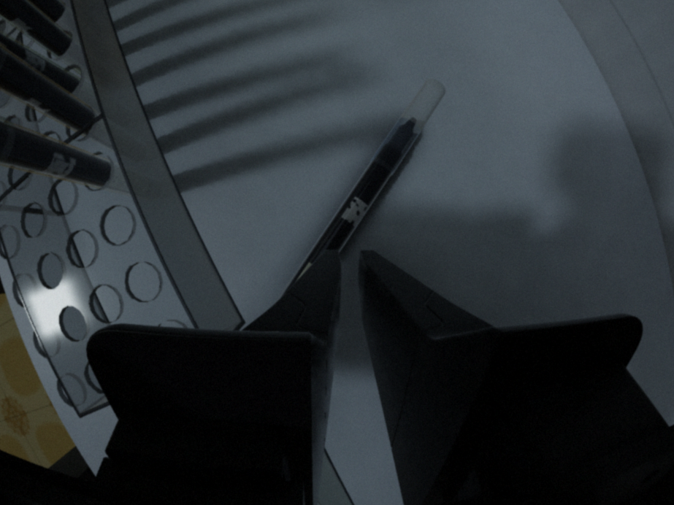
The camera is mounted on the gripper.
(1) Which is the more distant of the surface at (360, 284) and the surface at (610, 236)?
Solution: the surface at (610, 236)
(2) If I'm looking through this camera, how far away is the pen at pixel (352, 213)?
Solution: 135mm
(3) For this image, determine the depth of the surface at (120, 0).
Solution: 135mm
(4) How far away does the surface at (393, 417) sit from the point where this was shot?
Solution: 77mm
